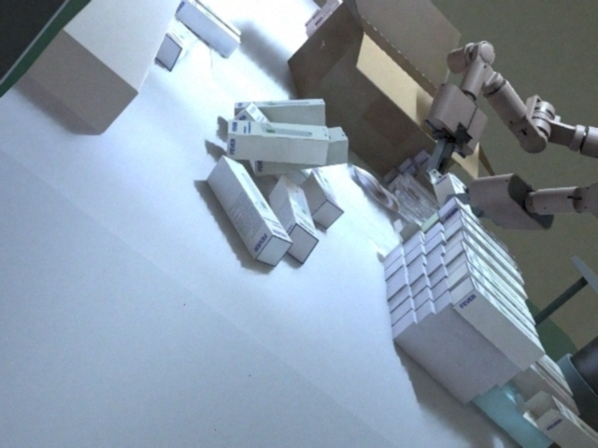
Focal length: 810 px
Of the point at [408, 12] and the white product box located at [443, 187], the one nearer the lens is the white product box located at [443, 187].
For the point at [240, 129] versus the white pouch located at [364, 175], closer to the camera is the point at [240, 129].
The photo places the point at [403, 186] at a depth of 1.94 metres.
